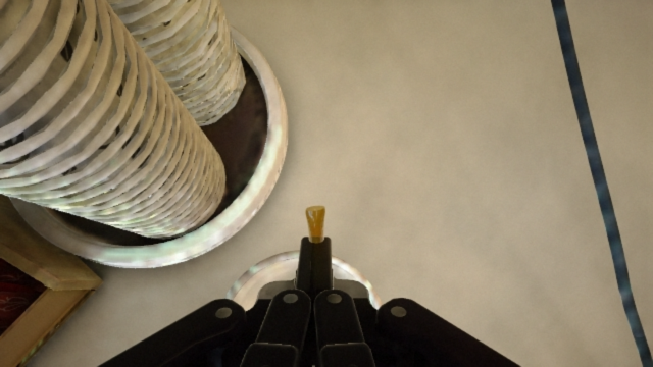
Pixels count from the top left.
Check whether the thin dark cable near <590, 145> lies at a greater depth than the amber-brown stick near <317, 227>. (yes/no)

yes

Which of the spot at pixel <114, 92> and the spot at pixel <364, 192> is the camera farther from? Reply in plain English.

The spot at pixel <364, 192> is more distant.

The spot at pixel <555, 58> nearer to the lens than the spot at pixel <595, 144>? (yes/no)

no

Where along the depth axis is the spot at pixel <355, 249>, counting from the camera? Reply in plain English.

Estimated at 31.0 cm.

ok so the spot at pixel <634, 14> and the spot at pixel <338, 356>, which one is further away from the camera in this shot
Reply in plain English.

Farther: the spot at pixel <634, 14>

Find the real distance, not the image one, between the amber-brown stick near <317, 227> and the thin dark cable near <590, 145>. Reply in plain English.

roughly 17.5 cm

